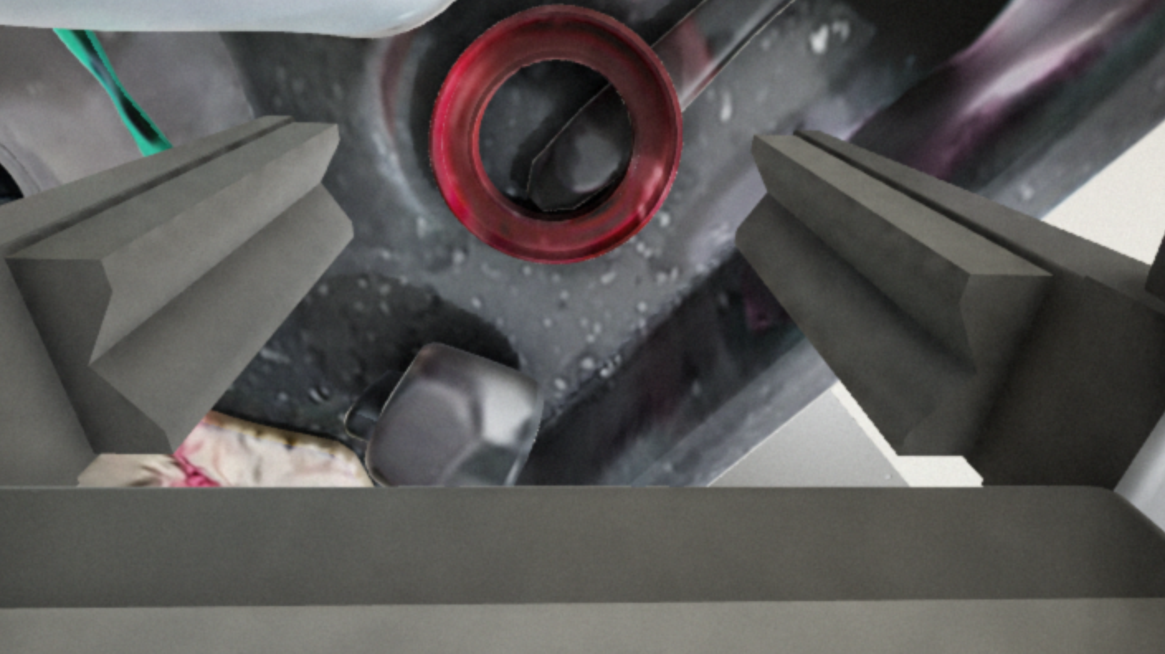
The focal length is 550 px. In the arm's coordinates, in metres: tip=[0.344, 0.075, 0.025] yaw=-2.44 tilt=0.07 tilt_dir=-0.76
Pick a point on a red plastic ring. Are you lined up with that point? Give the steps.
Red plastic ring: pixel (625, 55)
Spot straight below the gripper: (548, 154)
Offset right in the picture ≈ 0.016 m
Offset up in the picture ≈ 0.022 m
Picture right, in the arm's axes = (cos(yaw), sin(yaw)) = (cos(-2.44), sin(-2.44)) = (-0.764, -0.645)
Picture up, in the arm's axes = (-sin(yaw), cos(yaw)) = (0.645, -0.764)
Move = offset right * picture right + offset up * picture up = 0.016 * (-0.764, -0.645) + 0.022 * (0.645, -0.764) = (0.002, -0.027) m
New position = tip + move = (0.344, 0.075) + (0.002, -0.027) = (0.346, 0.048) m
Distance to move = sqrt(0.002^2 + (-0.027)^2) = 0.027 m
Lined up (within 0.02 m)? 0.027 >= 0.02, so no
